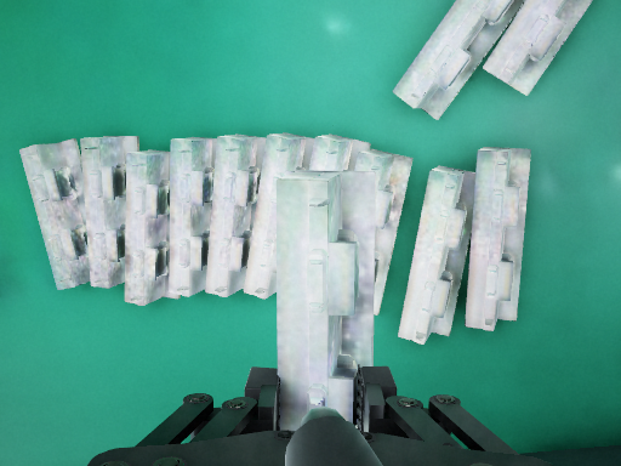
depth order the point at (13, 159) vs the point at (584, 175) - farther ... The point at (13, 159)
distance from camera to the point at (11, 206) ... 47.0 cm
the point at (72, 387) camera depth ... 47.7 cm
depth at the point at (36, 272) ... 47.2 cm
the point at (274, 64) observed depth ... 39.5 cm
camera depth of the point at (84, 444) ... 48.2 cm
